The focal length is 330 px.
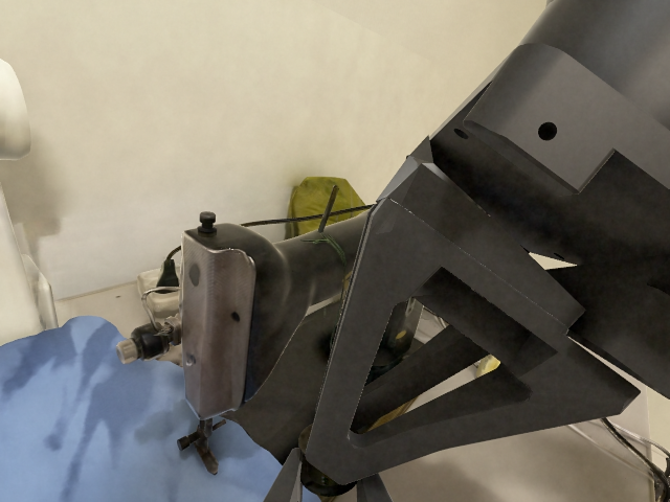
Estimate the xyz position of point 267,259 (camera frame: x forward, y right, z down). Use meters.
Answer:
(0.199, -0.040, 0.005)

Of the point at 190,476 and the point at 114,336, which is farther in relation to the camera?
the point at 114,336

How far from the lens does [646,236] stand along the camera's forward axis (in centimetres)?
6.2

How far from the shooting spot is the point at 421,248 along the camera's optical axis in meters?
0.067

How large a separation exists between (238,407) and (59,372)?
163 mm

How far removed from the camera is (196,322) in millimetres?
208

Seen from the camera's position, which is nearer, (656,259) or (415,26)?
(656,259)

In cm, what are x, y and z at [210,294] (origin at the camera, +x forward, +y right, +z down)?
(19.2, -7.1, 2.5)

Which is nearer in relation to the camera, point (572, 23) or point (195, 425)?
point (572, 23)

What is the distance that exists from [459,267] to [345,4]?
0.657 metres

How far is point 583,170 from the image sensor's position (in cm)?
4.6

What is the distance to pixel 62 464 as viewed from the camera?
23.6 centimetres

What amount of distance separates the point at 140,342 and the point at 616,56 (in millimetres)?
254

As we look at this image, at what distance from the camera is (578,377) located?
6.9 centimetres

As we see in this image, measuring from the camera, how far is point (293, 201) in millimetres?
631

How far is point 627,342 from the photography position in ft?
0.199

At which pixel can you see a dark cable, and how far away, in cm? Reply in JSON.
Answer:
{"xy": [644, 459], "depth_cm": 33.2}

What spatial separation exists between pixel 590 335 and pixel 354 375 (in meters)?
0.052

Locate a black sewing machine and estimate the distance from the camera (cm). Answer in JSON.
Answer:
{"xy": [229, 266], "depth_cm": 18.9}
